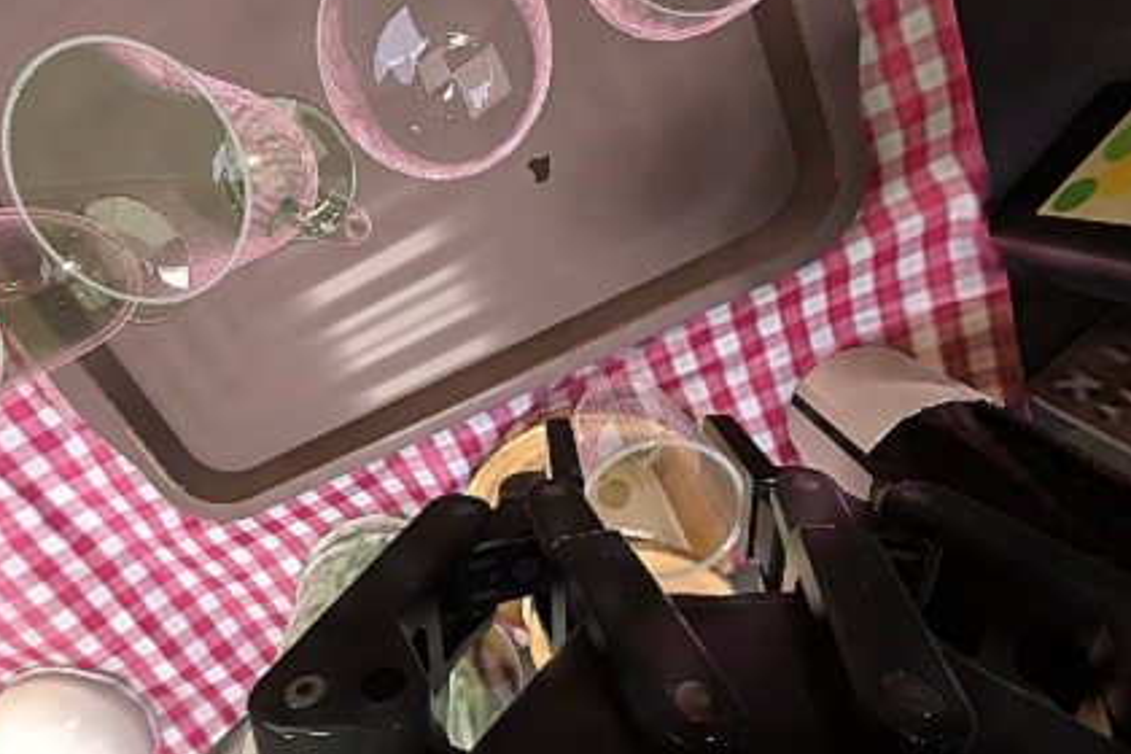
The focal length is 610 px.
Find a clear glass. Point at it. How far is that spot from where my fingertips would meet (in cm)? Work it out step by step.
Where the fingertips would meet: at (638, 448), depth ≈ 17.0 cm
Clear glass: at (421, 36), depth ≈ 27.3 cm
Forward = object depth − fingertip depth = 27.3 − 17.0 = 10.3 cm
Right of the fingertips ≈ -7.1 cm
Down from the fingertips ≈ -17.7 cm
Straight-line distance = √(forward² + right² + down²) = √(10.3² + (-7.1)² + (-17.7)²) = 21.7 cm
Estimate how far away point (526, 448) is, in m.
0.336
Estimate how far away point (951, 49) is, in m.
0.279
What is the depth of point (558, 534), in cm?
10.9
